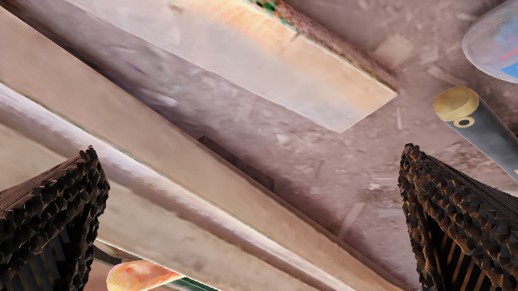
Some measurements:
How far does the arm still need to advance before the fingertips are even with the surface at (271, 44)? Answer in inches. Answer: 6.7in
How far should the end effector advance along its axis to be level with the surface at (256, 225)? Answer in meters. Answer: 0.195m
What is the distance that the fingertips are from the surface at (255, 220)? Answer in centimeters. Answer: 28.8cm
